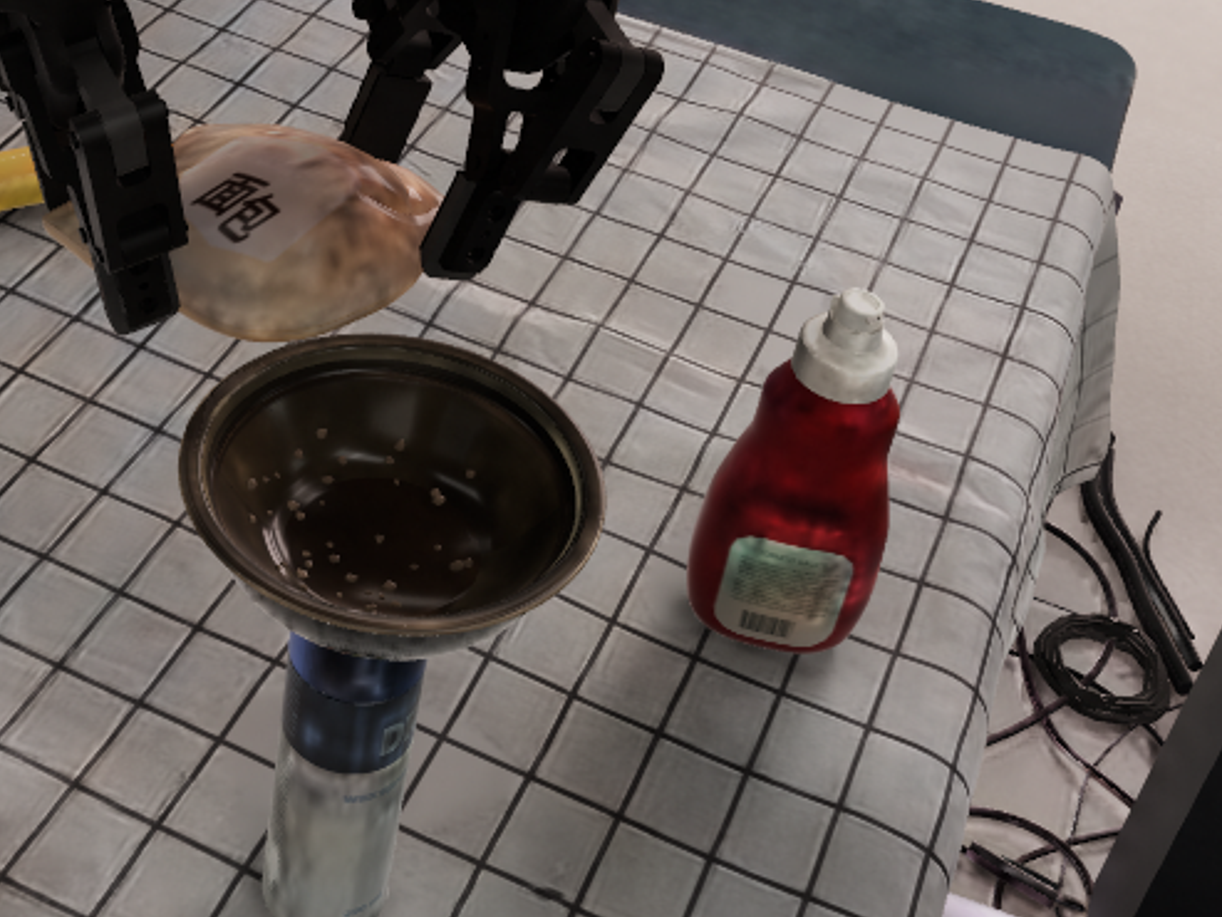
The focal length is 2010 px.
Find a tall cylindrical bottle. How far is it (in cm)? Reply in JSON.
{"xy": [345, 888], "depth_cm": 70.9}
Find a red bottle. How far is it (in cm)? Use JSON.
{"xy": [816, 482], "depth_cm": 80.4}
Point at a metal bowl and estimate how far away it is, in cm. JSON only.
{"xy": [477, 462], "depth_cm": 66.8}
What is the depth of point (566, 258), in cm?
108.4
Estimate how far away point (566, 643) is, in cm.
85.6
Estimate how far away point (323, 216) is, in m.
0.620
